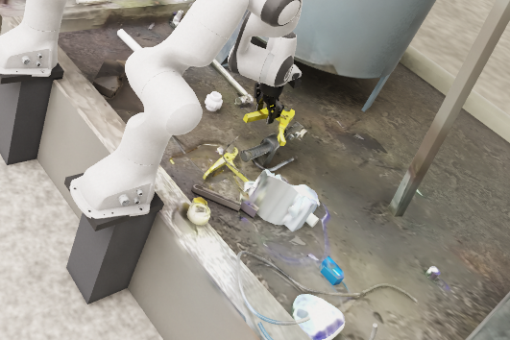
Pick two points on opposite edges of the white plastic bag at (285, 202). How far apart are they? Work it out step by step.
Physical size ≈ 21.6 cm
Edge pixels: (244, 185), (310, 213)
Apparent size = √((310 − 244)² + (213 − 185)²) = 72 px
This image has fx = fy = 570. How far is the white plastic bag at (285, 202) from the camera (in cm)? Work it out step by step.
Depth = focal length × physical size ÷ apparent size = 570 × 21.6 ÷ 72 = 171.0 cm
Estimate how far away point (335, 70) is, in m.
2.219
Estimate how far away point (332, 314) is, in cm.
147.6
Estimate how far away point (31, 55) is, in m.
1.726
